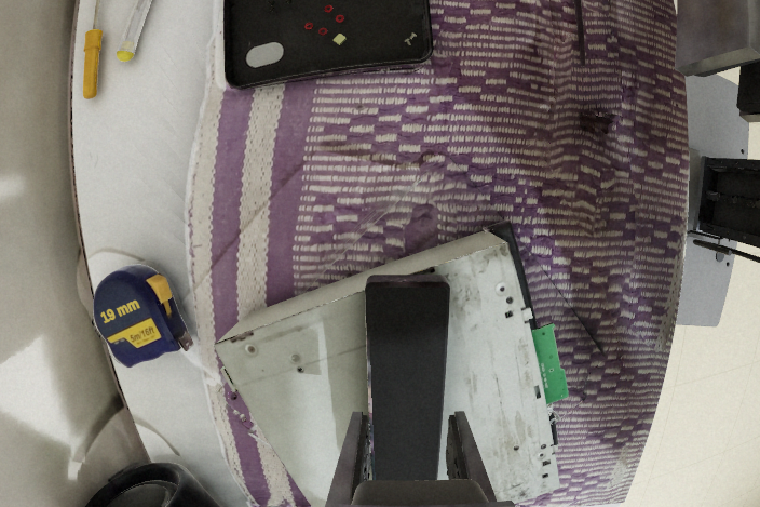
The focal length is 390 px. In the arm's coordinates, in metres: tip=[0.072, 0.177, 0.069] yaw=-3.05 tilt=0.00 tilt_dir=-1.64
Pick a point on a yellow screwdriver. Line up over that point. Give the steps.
Yellow screwdriver: pixel (91, 45)
Spot straight below the gripper: (406, 396)
Error right in the picture ≈ -0.219 m
Error up in the picture ≈ 0.219 m
Picture right, in the arm's axes = (cos(yaw), sin(yaw)) = (cos(-3.05), sin(-3.05)) = (-0.996, -0.091)
Picture up, in the arm's axes = (-sin(yaw), cos(yaw)) = (0.091, -0.996)
Move = error right × picture right + error up × picture up = -0.219 × (-0.996, -0.091) + 0.219 × (0.091, -0.996) = (0.238, -0.198) m
Target = tip + move = (0.072, 0.177) + (0.238, -0.198) = (0.310, -0.021) m
Length of the move = √(0.238² + (-0.198)²) = 0.310 m
Lined up before the move (within 0.02 m)? 0.310 ≥ 0.02, so no
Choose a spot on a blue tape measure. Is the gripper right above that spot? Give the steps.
Blue tape measure: pixel (134, 293)
Spot straight below the gripper: (406, 396)
Error right in the picture ≈ -0.168 m
Error up in the picture ≈ 0.043 m
Picture right, in the arm's axes = (cos(yaw), sin(yaw)) = (cos(-3.05), sin(-3.05)) = (-0.996, -0.091)
Picture up, in the arm's axes = (-sin(yaw), cos(yaw)) = (0.091, -0.996)
Move = error right × picture right + error up × picture up = -0.168 × (-0.996, -0.091) + 0.043 × (0.091, -0.996) = (0.171, -0.028) m
Target = tip + move = (0.072, 0.177) + (0.171, -0.028) = (0.243, 0.149) m
Length of the move = √(0.171² + (-0.028)²) = 0.173 m
Lined up (within 0.02 m)? 0.173 ≥ 0.02, so no
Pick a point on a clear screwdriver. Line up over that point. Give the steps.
Clear screwdriver: pixel (130, 34)
Spot straight below the gripper: (406, 396)
Error right in the picture ≈ -0.181 m
Error up in the picture ≈ 0.216 m
Picture right, in the arm's axes = (cos(yaw), sin(yaw)) = (cos(-3.05), sin(-3.05)) = (-0.996, -0.091)
Picture up, in the arm's axes = (-sin(yaw), cos(yaw)) = (0.091, -0.996)
Move = error right × picture right + error up × picture up = -0.181 × (-0.996, -0.091) + 0.216 × (0.091, -0.996) = (0.200, -0.199) m
Target = tip + move = (0.072, 0.177) + (0.200, -0.199) = (0.272, -0.022) m
Length of the move = √(0.200² + (-0.199)²) = 0.282 m
Lined up before the move (within 0.02 m)? 0.282 ≥ 0.02, so no
